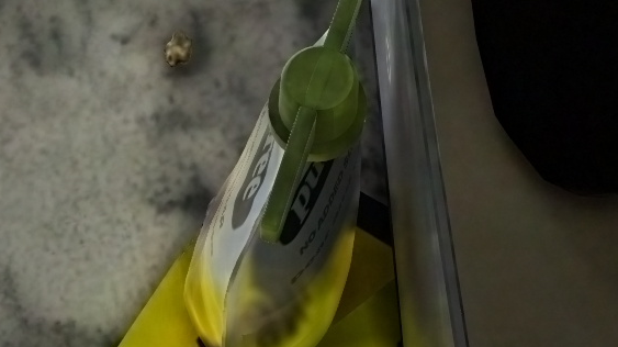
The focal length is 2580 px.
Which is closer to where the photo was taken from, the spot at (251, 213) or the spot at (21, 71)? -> The spot at (251, 213).
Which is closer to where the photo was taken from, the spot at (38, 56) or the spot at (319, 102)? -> The spot at (319, 102).
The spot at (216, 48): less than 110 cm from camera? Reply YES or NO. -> YES.
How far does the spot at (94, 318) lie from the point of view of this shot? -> 61.4 cm.
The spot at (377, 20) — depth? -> 62.3 cm.
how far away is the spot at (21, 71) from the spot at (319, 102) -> 15.5 cm.
